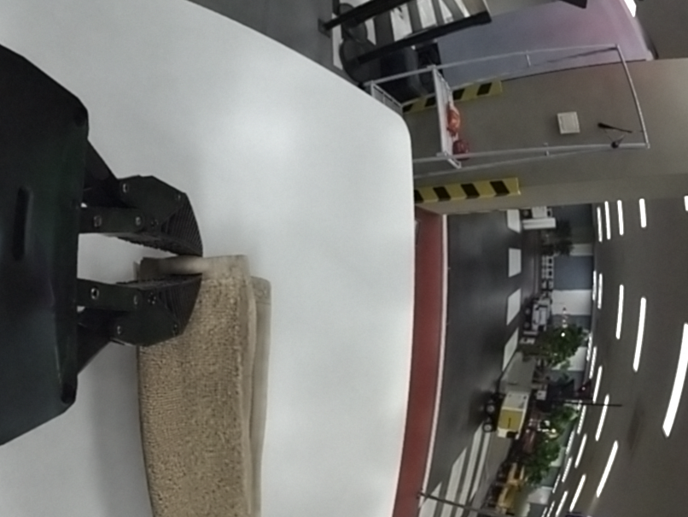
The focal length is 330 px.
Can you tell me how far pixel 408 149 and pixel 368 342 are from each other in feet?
0.99

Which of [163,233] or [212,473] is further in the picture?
[212,473]

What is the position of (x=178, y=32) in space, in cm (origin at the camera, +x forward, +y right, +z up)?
(20.4, -13.4, 18.8)

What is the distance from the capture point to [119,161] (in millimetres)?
181

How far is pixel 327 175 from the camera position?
1.153 ft

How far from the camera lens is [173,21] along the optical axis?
198 millimetres

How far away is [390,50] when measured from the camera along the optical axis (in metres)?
1.62

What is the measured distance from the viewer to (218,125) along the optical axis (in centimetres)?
24.3

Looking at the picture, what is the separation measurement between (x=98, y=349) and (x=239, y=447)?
0.516 ft

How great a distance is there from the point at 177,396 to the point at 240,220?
14.9 cm

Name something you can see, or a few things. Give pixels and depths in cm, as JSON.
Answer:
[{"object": "rack", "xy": [442, 91], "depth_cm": 166.6}]

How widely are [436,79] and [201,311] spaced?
182.6cm

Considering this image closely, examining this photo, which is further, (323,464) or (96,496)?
(323,464)

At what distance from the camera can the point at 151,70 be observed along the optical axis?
7.54 inches

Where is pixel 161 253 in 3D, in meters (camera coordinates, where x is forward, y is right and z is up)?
(0.211, -0.129, 0.002)

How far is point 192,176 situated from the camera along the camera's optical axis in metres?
0.23

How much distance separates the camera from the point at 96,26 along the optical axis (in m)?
0.15
